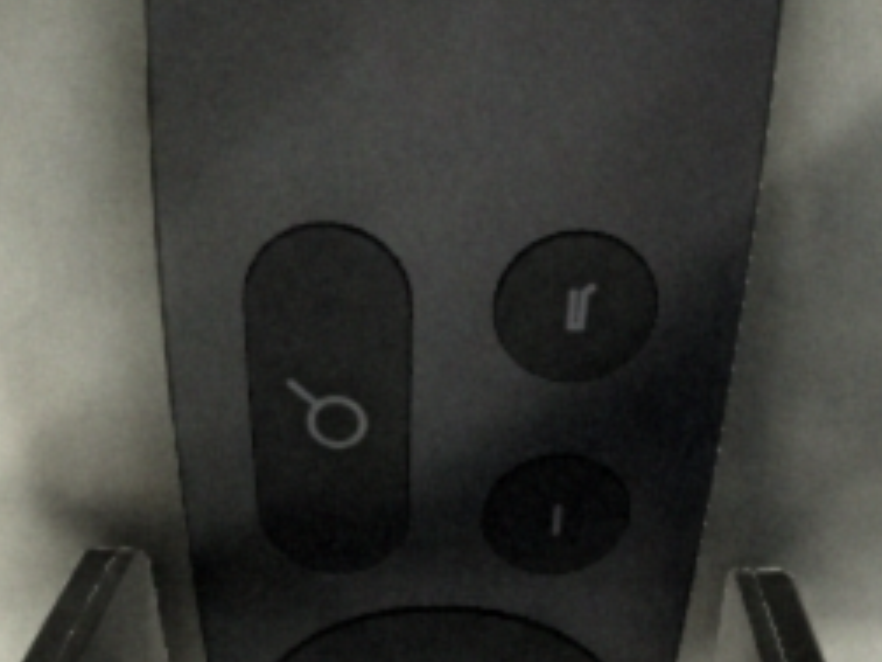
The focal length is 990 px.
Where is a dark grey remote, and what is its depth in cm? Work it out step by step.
Pixel: (386, 134)
Opposite edges: (157, 278), (749, 278)
Size in pixels = 749 - 157 = 592 px
True size ≈ 4.6 cm
Distance = focal length * true size / size in pixels = 990 * 4.6 / 592 = 7.7 cm
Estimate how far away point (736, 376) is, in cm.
9.0
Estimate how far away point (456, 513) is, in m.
0.083
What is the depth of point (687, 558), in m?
0.086
